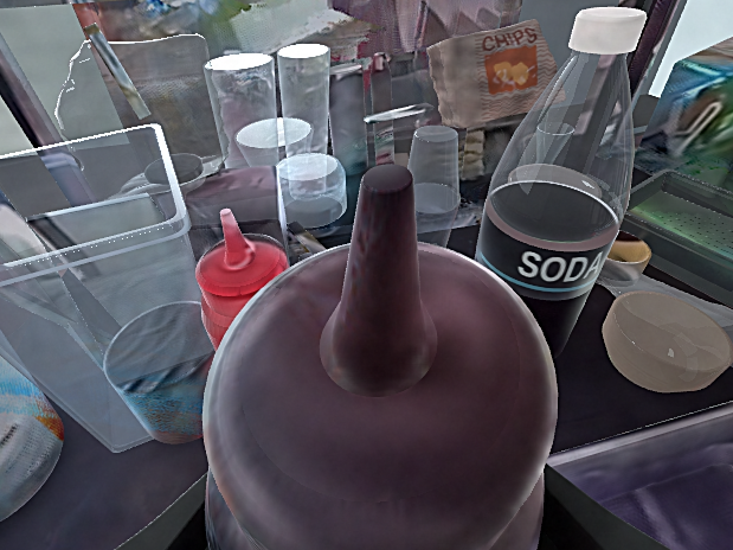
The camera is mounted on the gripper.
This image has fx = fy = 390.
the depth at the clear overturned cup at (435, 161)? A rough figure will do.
37 centimetres.
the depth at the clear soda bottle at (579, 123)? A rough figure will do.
23 centimetres.
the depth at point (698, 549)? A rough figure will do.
26 centimetres.
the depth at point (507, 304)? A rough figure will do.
7 centimetres.
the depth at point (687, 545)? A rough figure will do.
26 centimetres.
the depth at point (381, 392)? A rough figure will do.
6 centimetres.
